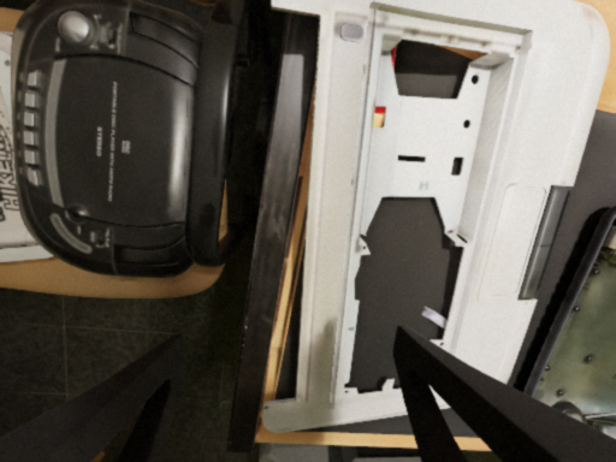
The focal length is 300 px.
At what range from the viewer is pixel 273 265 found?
185 mm

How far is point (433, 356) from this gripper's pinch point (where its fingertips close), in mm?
51

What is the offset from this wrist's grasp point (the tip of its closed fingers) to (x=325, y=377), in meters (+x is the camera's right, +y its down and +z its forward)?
(0.018, 0.054, 0.082)

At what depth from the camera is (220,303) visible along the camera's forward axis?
0.966m

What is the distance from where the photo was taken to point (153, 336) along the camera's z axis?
971mm

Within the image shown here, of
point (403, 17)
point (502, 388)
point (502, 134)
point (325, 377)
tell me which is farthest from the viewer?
point (325, 377)

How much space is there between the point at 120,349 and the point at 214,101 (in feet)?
3.411

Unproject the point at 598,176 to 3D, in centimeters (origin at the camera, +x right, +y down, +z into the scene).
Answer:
(20.3, -3.8, 20.7)

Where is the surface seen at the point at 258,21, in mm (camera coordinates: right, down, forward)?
(-76, -318, 450)

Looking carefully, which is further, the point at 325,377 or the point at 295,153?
the point at 325,377

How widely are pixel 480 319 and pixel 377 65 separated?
0.179 meters

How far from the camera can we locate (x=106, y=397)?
67mm

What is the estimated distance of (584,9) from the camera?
0.157m

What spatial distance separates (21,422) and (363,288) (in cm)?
142.0

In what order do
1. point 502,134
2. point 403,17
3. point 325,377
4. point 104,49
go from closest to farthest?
point 403,17, point 502,134, point 325,377, point 104,49

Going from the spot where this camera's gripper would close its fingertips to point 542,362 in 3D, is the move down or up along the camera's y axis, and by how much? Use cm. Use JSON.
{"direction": "down", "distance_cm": 5.5}

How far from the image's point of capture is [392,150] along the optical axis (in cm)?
17.5

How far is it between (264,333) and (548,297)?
0.215m

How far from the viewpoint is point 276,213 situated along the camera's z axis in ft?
0.584

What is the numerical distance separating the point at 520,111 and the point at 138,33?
302mm

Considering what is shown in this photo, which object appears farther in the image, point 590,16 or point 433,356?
point 590,16

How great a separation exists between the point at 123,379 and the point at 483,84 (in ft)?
0.717

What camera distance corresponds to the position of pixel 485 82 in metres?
0.175

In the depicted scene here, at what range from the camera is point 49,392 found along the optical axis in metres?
0.985

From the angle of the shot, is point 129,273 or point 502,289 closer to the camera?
point 502,289

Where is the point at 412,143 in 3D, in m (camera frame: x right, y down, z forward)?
(0.062, -0.052, 0.177)

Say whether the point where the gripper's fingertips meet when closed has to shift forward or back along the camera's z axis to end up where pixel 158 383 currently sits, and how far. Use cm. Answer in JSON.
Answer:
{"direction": "back", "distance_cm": 2.4}
